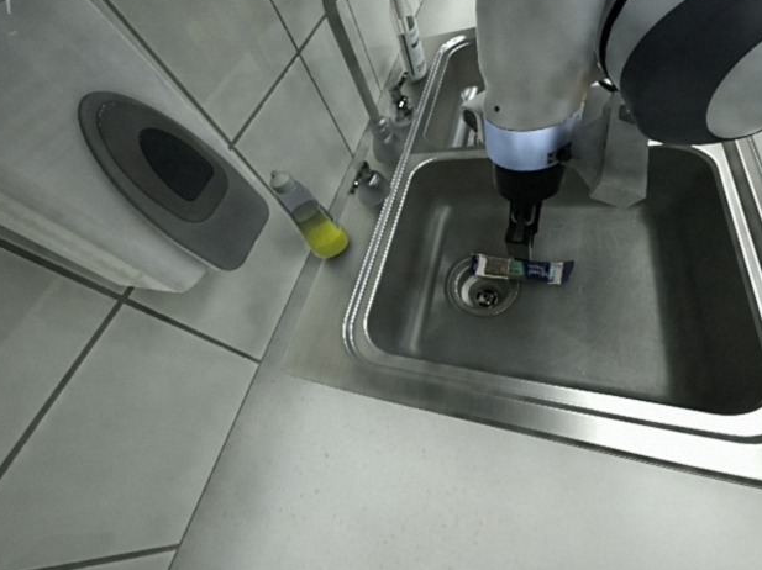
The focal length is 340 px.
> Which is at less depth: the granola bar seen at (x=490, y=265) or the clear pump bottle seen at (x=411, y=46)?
The granola bar.
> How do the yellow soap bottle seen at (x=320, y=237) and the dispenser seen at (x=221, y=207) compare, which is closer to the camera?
The dispenser.
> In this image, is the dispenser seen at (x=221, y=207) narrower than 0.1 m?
Yes.
